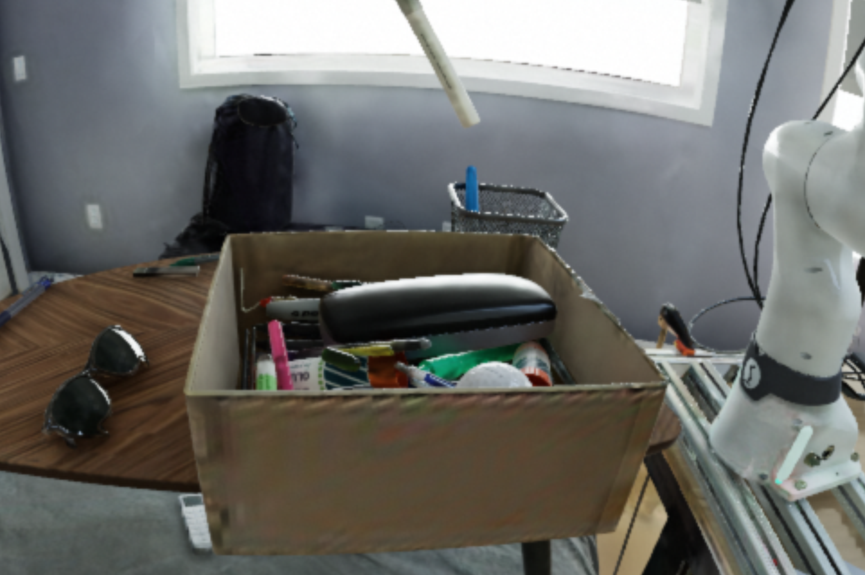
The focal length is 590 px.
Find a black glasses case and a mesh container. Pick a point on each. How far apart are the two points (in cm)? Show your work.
Black glasses case: at (466, 302), depth ~ 37.0 cm
Mesh container: at (466, 212), depth ~ 47.0 cm
Gap across the image ~ 8.6 cm
Depth gap = 47.0 - 37.0 = 10.0 cm
Total distance = sqrt(gap across the image**2 + depth gap**2) = sqrt(8.6**2 + 10.0**2) = 13.2 cm
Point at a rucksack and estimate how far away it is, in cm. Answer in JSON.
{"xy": [254, 168], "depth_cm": 199.6}
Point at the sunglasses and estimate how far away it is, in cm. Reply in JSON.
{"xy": [69, 414], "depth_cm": 35.8}
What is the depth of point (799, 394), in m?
0.51
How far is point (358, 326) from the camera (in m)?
0.35
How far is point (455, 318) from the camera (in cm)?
36.3
